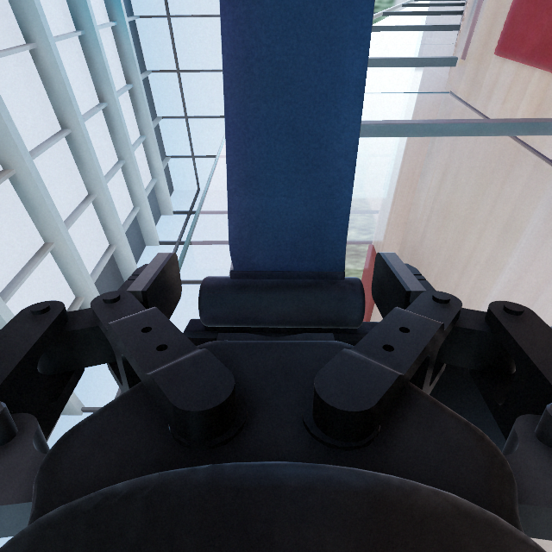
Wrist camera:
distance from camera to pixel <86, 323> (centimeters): 10.1
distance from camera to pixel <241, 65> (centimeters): 11.0
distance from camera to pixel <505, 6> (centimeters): 129.0
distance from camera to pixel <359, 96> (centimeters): 11.4
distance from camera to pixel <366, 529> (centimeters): 2.5
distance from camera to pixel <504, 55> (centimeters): 129.6
